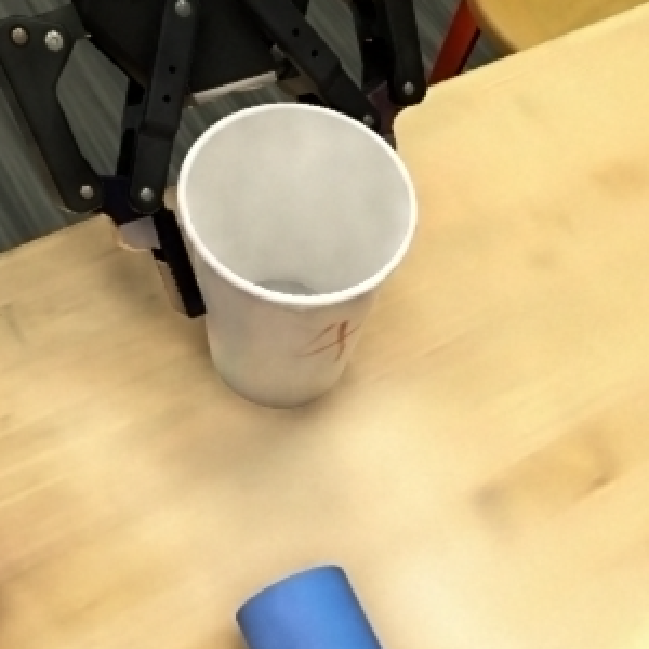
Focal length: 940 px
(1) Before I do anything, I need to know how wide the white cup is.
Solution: 0.07 meters
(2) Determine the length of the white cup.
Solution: 0.10 meters
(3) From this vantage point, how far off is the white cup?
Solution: 0.35 meters
